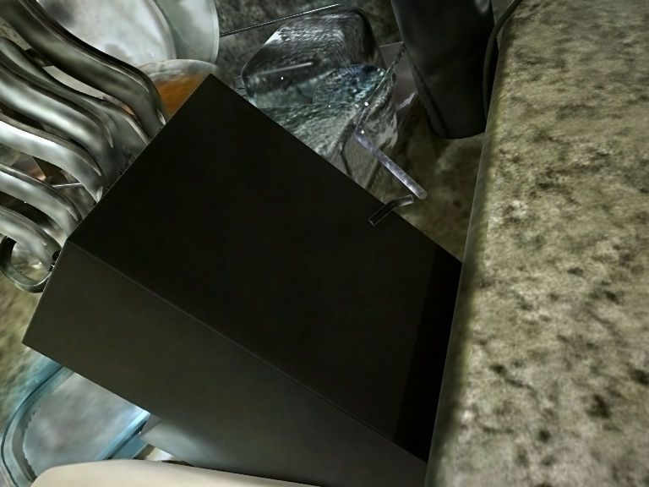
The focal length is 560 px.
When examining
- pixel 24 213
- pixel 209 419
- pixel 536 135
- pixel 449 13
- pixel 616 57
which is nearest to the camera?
pixel 209 419

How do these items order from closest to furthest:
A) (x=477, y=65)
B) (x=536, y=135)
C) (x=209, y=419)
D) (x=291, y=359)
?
(x=291, y=359), (x=209, y=419), (x=536, y=135), (x=477, y=65)

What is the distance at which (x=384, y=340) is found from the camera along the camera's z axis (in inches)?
10.81

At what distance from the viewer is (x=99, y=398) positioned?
1.500 feet

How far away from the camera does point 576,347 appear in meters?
0.218

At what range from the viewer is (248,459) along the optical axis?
0.316m

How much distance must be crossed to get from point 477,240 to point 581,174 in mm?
66

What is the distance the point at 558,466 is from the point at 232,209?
0.168 m

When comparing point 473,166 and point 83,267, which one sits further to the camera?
point 473,166

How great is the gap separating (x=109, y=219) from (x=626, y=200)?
0.234 m

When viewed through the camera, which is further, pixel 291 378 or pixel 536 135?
pixel 536 135

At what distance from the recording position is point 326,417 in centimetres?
25.1

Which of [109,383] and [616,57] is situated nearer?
[109,383]

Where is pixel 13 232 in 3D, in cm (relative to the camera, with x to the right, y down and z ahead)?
(-16.2, -0.6, 29.2)

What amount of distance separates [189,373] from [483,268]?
0.481ft

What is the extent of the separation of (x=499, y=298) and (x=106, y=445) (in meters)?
0.320

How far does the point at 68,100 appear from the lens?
27.0 centimetres

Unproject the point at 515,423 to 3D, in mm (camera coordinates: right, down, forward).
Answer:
(70, 66, 205)

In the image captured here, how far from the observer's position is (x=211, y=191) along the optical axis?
25.8 centimetres

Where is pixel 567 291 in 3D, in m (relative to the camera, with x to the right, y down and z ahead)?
(0.104, 0.020, 0.239)

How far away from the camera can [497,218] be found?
0.944ft

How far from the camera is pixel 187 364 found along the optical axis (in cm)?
25.3

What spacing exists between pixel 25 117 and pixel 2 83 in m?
0.334
